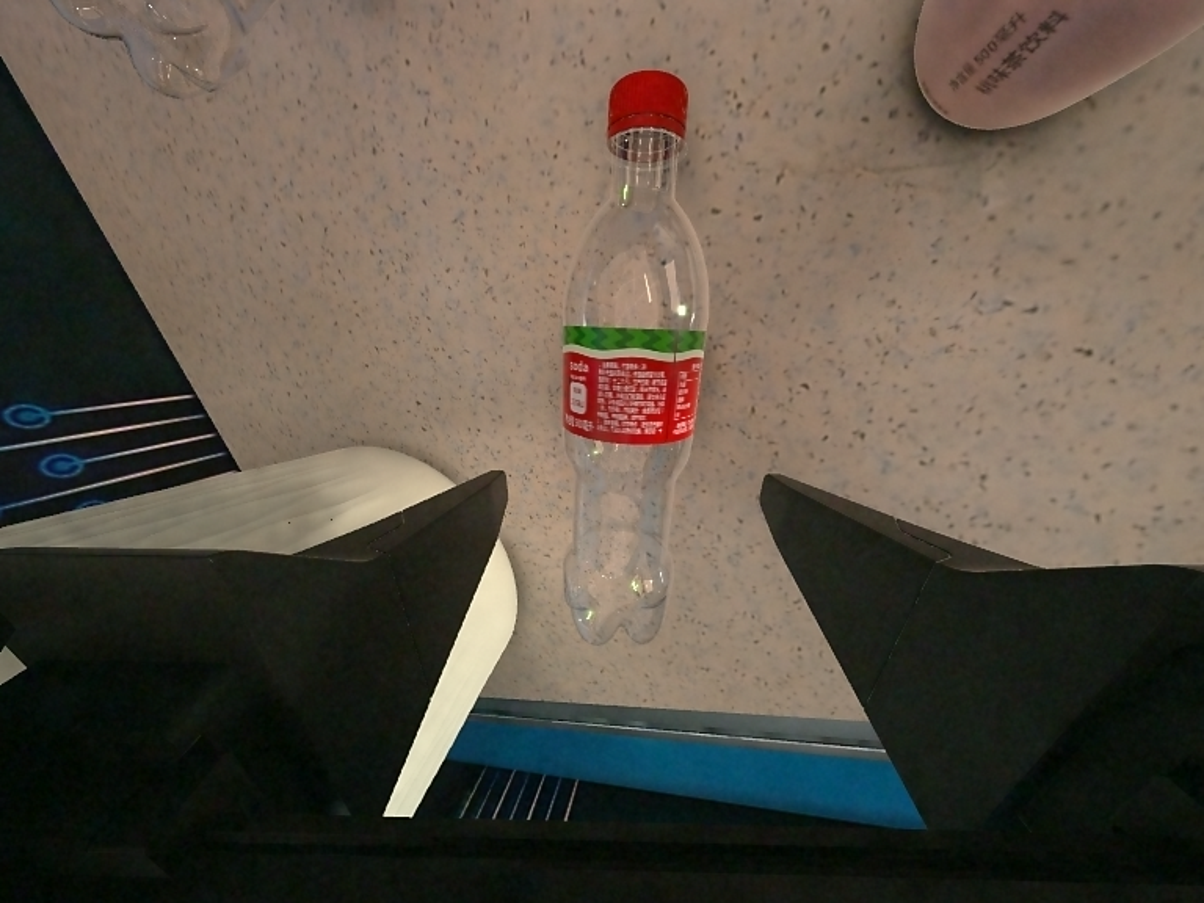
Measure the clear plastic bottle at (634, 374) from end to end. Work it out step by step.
Real size: about 21.8 cm
Edges: (634, 114), (634, 642)
Apparent size = 642 - 114 = 528 px
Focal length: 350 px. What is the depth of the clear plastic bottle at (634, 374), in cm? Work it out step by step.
Depth = focal length * real size / apparent size = 350 * 21.8 / 528 = 14.5 cm
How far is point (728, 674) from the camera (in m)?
0.239
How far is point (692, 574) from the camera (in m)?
0.223
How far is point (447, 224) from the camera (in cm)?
19.8
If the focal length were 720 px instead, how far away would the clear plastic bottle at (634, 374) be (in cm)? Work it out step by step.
Depth = focal length * real size / apparent size = 720 * 21.8 / 528 = 29.7 cm
